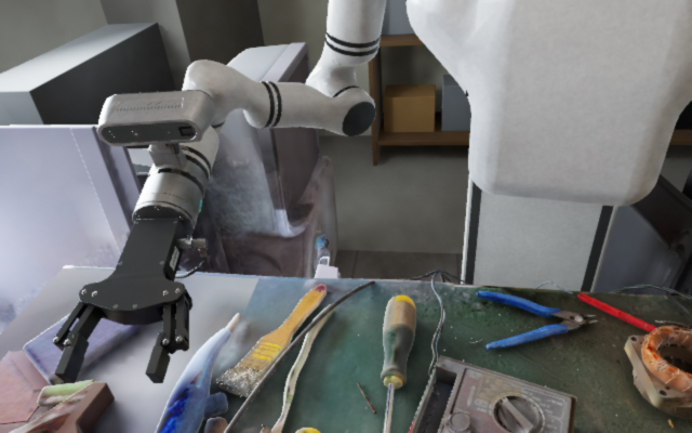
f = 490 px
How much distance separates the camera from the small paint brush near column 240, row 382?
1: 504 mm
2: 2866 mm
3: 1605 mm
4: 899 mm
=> 1
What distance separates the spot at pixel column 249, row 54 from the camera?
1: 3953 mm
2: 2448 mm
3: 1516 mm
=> 3
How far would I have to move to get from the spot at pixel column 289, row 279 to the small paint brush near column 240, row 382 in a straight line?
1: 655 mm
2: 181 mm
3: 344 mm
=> 2
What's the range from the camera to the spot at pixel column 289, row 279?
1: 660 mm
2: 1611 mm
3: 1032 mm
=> 1
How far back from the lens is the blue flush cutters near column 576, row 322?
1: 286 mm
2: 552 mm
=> 2
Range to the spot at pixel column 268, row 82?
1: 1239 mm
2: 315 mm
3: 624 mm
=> 3
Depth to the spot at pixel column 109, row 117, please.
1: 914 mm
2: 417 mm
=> 2
